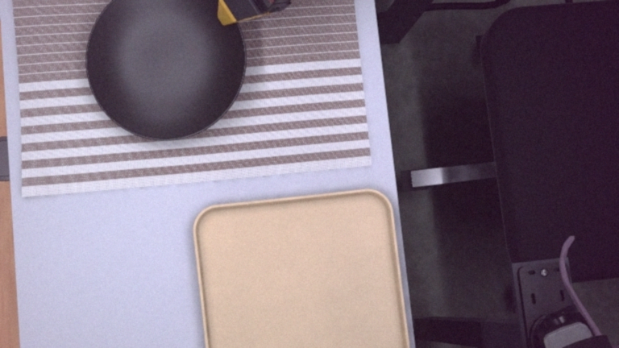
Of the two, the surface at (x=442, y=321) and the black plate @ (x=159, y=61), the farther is the surface at (x=442, y=321).
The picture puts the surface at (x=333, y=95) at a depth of 1.34 meters.
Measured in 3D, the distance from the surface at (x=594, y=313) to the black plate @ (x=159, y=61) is 1.20 meters.
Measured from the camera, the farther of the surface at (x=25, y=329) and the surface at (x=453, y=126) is the surface at (x=453, y=126).
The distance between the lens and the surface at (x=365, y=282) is 1.30 meters.
